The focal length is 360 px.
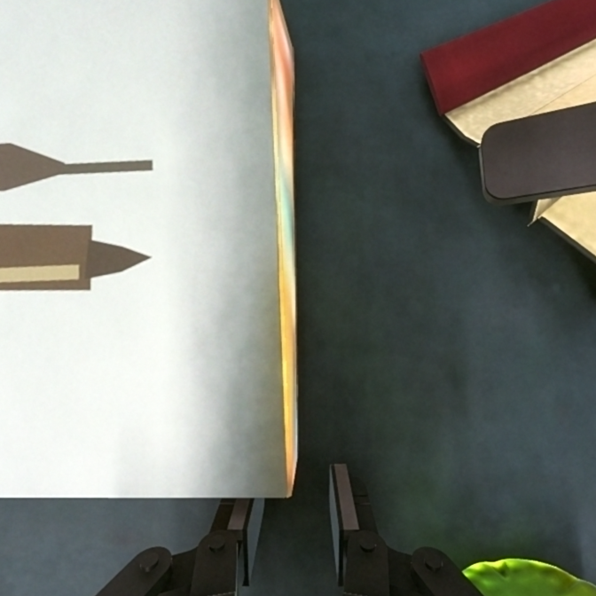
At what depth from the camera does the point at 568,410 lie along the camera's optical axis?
162 millimetres

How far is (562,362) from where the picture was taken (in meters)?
0.164

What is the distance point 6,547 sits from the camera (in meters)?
0.166

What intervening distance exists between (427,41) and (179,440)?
0.219 metres

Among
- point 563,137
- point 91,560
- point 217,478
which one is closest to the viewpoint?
point 563,137

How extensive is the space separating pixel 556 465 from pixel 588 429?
0.022 metres

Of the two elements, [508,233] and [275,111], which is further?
[508,233]

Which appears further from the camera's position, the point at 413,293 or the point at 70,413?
the point at 413,293

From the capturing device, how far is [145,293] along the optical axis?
131 mm

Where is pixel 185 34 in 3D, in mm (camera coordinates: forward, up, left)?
(140, 103, 44)

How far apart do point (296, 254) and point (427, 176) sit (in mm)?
76

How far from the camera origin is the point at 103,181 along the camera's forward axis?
0.445 ft

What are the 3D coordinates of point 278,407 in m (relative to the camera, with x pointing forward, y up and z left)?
(0.125, -0.038, 0.007)

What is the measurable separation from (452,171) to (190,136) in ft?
0.407

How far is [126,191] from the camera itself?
5.31 inches

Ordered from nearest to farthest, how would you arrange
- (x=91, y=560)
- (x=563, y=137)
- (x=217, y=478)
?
1. (x=563, y=137)
2. (x=217, y=478)
3. (x=91, y=560)

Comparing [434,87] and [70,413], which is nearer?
[70,413]

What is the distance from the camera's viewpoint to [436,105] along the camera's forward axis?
0.173 m

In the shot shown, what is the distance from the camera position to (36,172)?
0.449 feet

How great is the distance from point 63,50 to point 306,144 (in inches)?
4.11

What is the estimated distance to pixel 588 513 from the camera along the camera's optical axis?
0.517ft

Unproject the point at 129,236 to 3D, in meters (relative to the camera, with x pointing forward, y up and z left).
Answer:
(0.133, 0.023, 0.062)

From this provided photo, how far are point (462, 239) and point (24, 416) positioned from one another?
0.639ft
